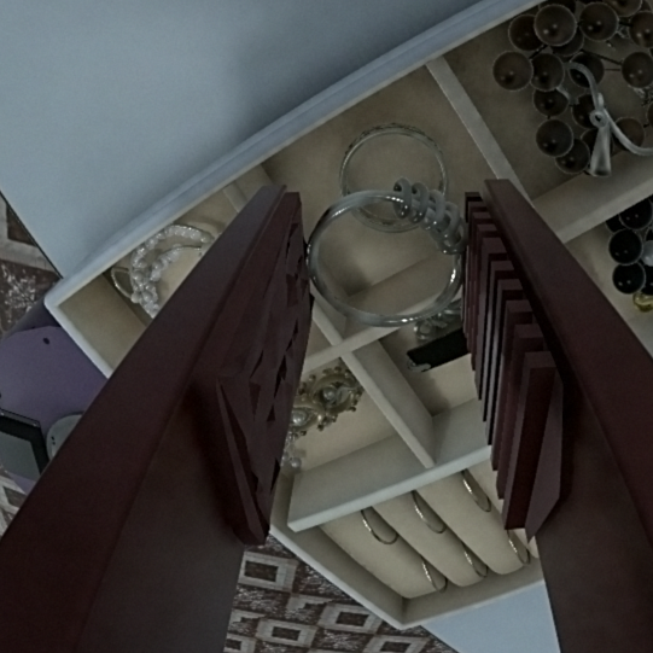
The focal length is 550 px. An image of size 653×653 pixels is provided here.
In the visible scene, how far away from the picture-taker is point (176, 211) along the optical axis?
0.098 meters

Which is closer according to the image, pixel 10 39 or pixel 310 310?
pixel 310 310

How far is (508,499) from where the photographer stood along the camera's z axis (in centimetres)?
4.7

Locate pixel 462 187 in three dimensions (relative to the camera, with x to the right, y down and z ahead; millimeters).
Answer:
(28, -29, 110)

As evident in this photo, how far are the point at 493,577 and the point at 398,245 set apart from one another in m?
0.119

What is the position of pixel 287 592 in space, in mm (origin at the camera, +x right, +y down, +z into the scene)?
(-136, 817, 1570)

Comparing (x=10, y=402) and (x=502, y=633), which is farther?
(x=10, y=402)

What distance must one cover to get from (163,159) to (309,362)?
56 millimetres

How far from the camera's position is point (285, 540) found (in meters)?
0.147

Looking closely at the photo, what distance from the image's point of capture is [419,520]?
0.150m

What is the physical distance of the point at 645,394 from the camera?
0.106 feet

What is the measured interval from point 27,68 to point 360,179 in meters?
0.085

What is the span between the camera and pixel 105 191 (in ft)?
0.402

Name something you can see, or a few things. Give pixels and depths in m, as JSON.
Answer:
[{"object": "silver jewelry", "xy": [339, 208], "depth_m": 0.072}]

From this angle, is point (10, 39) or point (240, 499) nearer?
point (240, 499)

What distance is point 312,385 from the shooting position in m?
0.141

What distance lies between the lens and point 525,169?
0.106m

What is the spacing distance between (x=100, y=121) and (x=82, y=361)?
718 millimetres
